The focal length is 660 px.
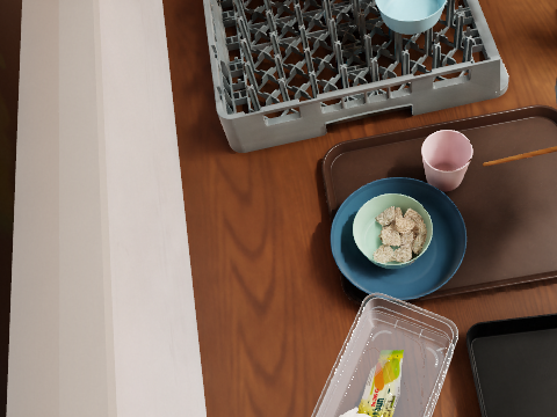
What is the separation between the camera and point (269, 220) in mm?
1100

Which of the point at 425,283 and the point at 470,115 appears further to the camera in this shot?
the point at 470,115

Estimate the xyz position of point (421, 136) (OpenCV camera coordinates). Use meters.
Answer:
(0.242, -0.122, 1.113)

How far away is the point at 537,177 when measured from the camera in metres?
1.047

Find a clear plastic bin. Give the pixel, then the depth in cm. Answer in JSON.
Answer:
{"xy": [382, 335], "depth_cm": 97.4}

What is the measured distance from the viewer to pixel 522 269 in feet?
3.230

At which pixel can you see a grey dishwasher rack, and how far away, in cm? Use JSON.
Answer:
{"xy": [359, 103], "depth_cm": 109.9}

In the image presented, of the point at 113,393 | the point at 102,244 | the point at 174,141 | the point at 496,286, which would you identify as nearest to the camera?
the point at 113,393

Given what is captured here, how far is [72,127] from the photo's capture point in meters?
0.791

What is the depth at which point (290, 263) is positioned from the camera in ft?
3.473

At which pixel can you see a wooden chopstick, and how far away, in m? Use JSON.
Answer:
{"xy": [534, 154], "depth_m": 0.913}

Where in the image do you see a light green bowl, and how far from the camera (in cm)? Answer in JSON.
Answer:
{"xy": [366, 214], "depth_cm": 103.4}

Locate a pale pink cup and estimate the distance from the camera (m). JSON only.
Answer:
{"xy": [453, 156], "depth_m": 1.063}

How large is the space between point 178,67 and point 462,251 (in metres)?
0.658

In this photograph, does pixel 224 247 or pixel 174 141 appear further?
pixel 174 141

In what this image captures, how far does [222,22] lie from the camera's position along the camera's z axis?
1293mm

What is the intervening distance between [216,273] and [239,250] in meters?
0.053

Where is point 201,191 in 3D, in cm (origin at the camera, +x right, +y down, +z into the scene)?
(-13.4, -2.9, 114.9)

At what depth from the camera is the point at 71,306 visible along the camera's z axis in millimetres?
684

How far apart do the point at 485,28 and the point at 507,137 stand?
224 millimetres

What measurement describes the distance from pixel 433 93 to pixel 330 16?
25.4cm

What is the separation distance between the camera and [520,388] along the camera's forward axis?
911 millimetres

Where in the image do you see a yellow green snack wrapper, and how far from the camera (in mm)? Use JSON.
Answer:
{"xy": [373, 404], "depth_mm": 920}
